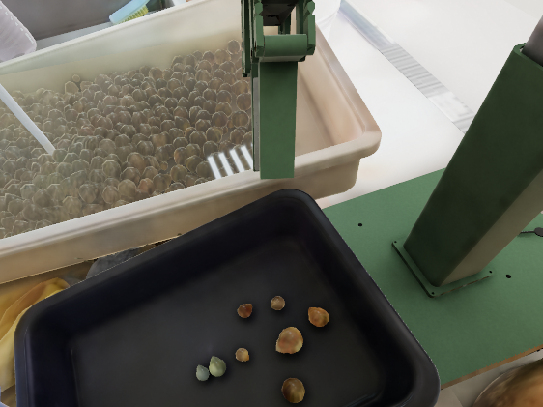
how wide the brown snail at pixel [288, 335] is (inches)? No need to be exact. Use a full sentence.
Width-wise, the brown snail at pixel [288, 335] comes in at 1 in.
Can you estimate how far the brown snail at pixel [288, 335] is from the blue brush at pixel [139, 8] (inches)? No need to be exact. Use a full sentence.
The vector from the blue brush at pixel [139, 8] to the brown snail at pixel [288, 335] has a length of 36 in.
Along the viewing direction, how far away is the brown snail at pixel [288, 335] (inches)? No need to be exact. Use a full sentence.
From where the picture was taken, the brown snail at pixel [288, 335] is about 13 in away.
